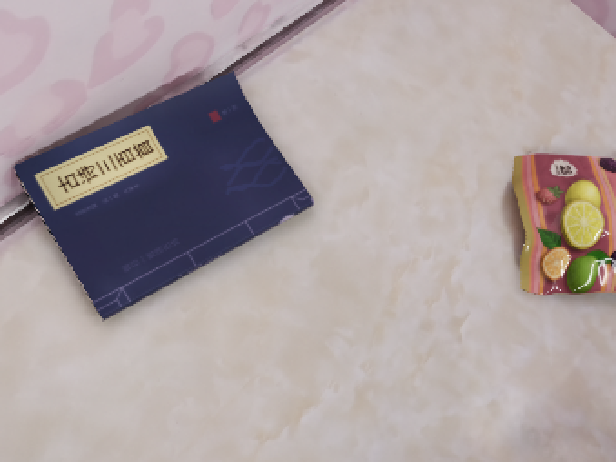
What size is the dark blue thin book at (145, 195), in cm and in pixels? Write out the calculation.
True span ≈ 18.3 cm
Edge pixels: (56, 244), (265, 130)
Apparent span = sqrt((265 - 56)^2 + (244 - 130)^2) = 238 px
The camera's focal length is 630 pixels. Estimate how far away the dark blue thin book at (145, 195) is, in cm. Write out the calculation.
Distance from the camera = focal length * true span / apparent span = 630 * 18.3 / 238 = 48.4 cm
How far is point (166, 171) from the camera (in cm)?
48.2
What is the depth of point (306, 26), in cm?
60.3
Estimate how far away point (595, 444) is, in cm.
48.2
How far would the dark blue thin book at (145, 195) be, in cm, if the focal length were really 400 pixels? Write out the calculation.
Distance from the camera = focal length * true span / apparent span = 400 * 18.3 / 238 = 30.8 cm
